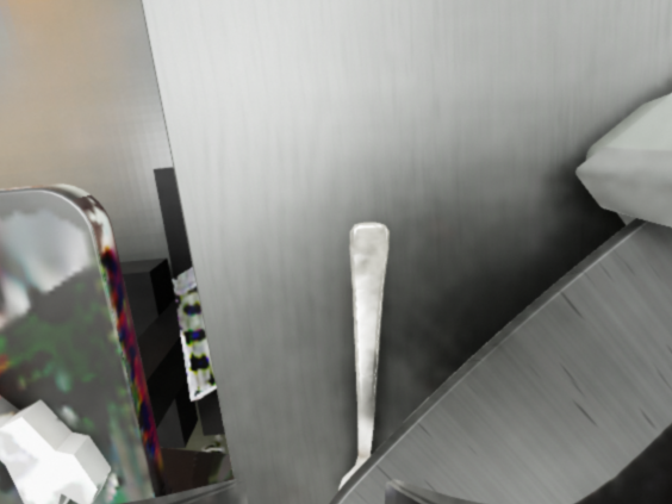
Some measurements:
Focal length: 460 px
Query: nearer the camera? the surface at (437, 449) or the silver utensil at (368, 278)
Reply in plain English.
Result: From the camera's viewpoint, the closer of the surface at (437, 449) and the silver utensil at (368, 278) is the surface at (437, 449).
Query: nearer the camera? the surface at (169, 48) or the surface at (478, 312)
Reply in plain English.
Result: From the camera's viewpoint, the closer of the surface at (169, 48) and the surface at (478, 312) is the surface at (169, 48).
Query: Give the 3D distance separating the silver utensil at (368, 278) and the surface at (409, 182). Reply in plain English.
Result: distance from the silver utensil at (368, 278) to the surface at (409, 182) is roughly 4.5 cm
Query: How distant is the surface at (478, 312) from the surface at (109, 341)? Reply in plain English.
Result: As the crow flies, the surface at (109, 341) to the surface at (478, 312) is 16.4 cm.
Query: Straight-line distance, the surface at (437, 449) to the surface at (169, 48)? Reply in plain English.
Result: distance from the surface at (437, 449) to the surface at (169, 48) is roughly 18.1 cm
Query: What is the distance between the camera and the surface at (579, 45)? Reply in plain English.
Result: Measured from the camera, the surface at (579, 45) is 18.3 cm away.
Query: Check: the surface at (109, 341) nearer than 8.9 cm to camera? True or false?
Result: false
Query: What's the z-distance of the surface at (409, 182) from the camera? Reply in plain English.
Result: The range from the camera to the surface at (409, 182) is 19.6 cm.
